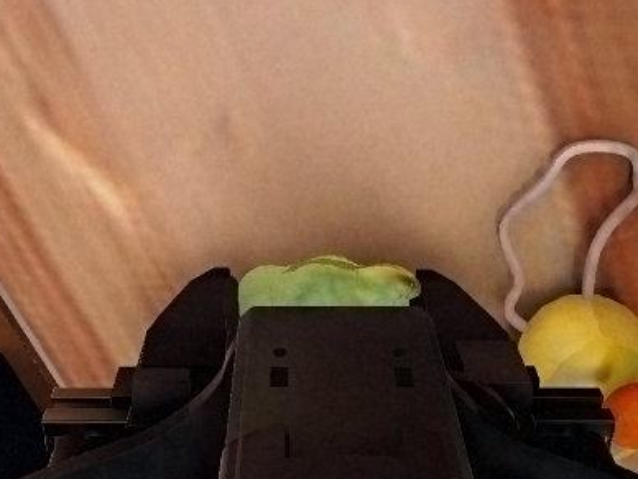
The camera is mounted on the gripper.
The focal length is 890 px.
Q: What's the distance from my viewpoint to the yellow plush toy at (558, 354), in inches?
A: 8.0 inches
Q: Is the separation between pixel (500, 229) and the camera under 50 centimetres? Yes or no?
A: yes
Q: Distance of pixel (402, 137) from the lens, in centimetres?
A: 20.3 centimetres
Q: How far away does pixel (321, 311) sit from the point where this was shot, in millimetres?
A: 128 millimetres
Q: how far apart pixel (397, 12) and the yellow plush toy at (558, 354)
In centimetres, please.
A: 8.4 centimetres
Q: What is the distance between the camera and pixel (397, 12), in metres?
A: 0.190 metres
